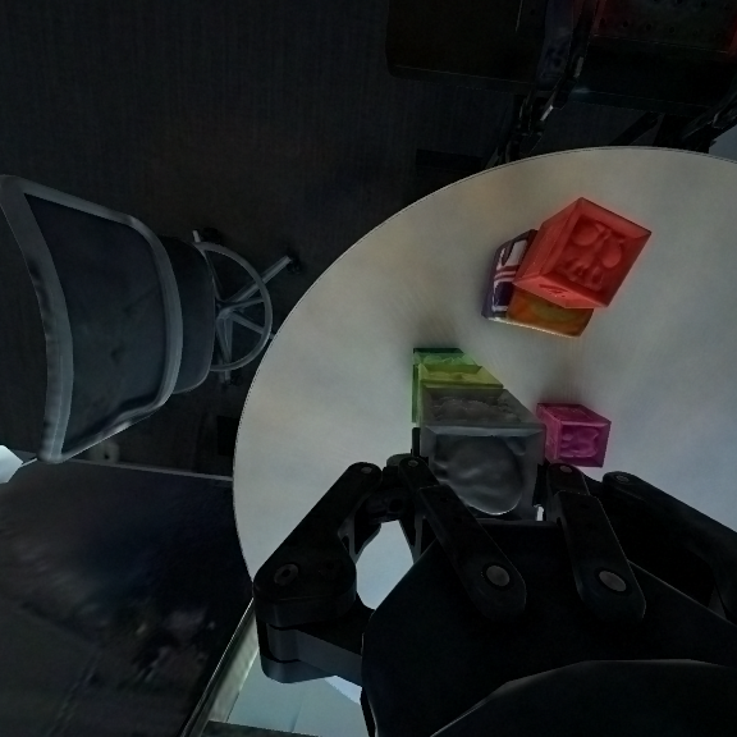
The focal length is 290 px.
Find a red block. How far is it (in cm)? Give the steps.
Location: (567, 269)
Edges: (558, 304), (606, 208)
Size in the image = sqrt((606 - 558)^2 + (304 - 208)^2) = 107 px
Actual size: about 7.7 cm
Depth = focal length * actual size / size in the image = 290 * 7.7 / 107 = 20.9 cm
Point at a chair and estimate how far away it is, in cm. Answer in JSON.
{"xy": [134, 353], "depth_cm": 57.8}
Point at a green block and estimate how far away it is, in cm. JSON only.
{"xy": [438, 360], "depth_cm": 26.7}
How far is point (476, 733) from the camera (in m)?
0.033
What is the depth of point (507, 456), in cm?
12.8
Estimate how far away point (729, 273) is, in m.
0.315
